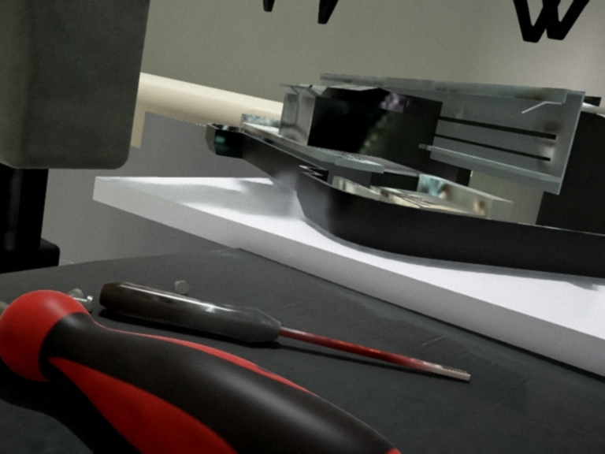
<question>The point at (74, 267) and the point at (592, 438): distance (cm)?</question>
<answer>21.1</answer>
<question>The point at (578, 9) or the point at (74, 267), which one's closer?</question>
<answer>point at (74, 267)</answer>
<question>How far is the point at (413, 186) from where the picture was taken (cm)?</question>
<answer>48.6</answer>
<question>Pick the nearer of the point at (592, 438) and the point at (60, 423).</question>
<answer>point at (60, 423)</answer>
